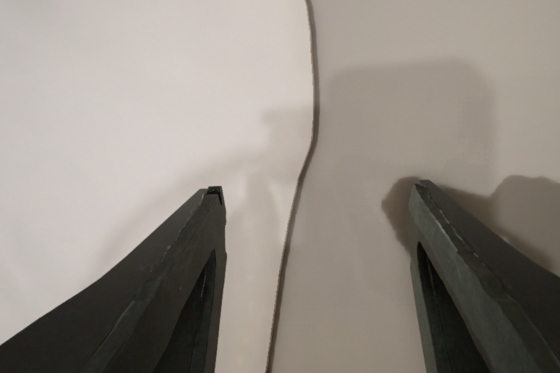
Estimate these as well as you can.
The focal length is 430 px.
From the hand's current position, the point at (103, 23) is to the left.
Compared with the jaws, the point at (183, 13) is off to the left.
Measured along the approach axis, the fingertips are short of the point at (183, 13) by 72 millimetres.
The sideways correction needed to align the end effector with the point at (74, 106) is 97 millimetres to the left.
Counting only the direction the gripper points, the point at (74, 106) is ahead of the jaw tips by 75 millimetres.
